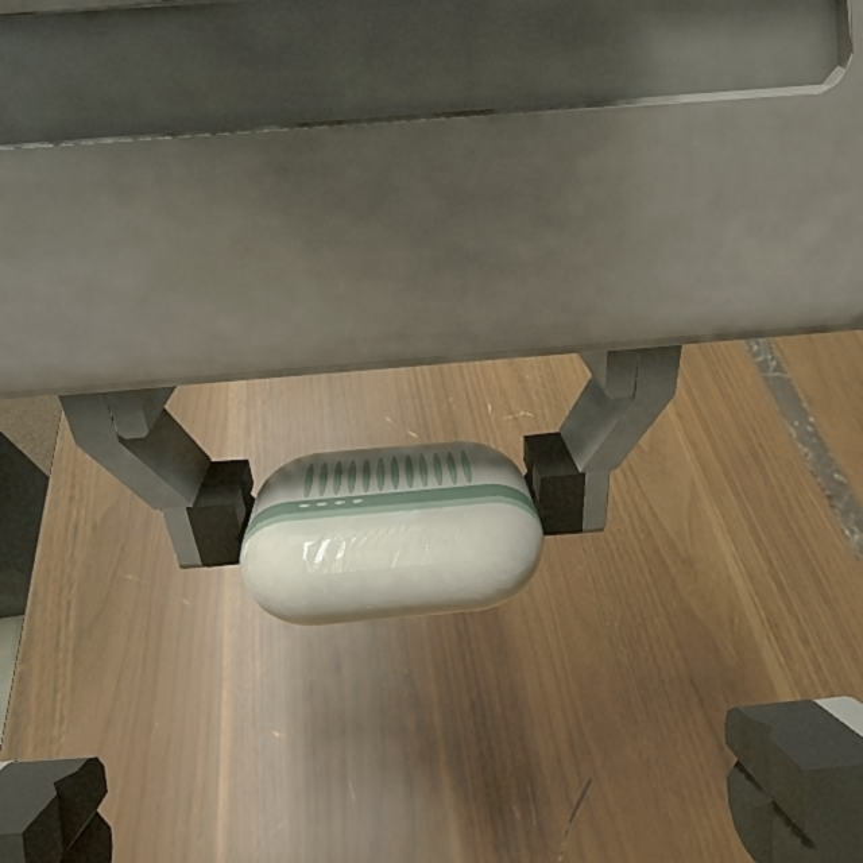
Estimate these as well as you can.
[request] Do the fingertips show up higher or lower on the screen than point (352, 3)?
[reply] Lower.
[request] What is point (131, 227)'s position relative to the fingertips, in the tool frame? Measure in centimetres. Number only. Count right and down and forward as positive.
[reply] (-4.2, -7.4, 1.9)
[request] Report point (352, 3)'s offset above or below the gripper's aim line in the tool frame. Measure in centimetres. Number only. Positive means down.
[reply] -10.1
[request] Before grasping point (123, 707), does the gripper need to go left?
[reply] Yes.
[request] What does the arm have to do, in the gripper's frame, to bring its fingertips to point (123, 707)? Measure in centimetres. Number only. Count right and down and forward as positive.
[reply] (-14.8, 11.0, 25.8)
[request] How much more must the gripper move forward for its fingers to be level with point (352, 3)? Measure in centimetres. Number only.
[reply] 1.0
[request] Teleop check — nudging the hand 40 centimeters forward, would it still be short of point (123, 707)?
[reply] No.
